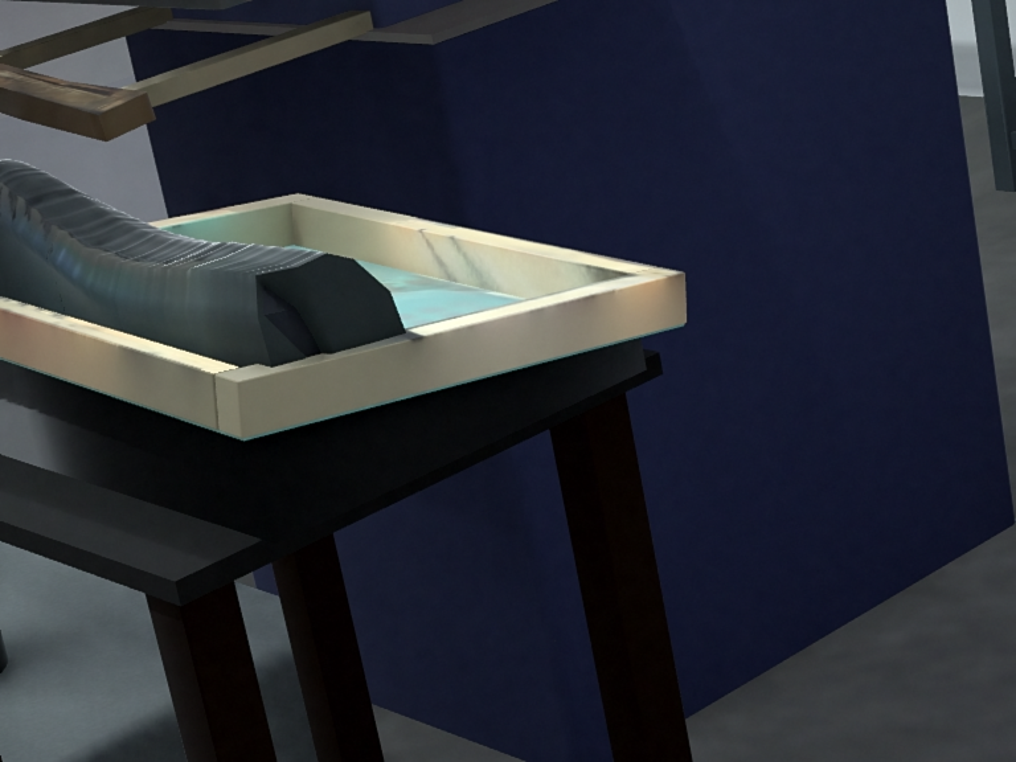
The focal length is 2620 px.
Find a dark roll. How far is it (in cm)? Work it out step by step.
Location: (332, 306)
Edge pixels: (187, 322), (376, 279)
Span in the image = √((376 − 187)² + (322 − 279)²) = 194 px
Physical span ≈ 13.1 cm
Distance = focal length × physical span ÷ span in the image = 2620 × 13.1 ÷ 194 = 176.9 cm
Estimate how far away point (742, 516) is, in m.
2.769
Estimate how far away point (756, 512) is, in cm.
278.1
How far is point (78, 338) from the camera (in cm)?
182.2
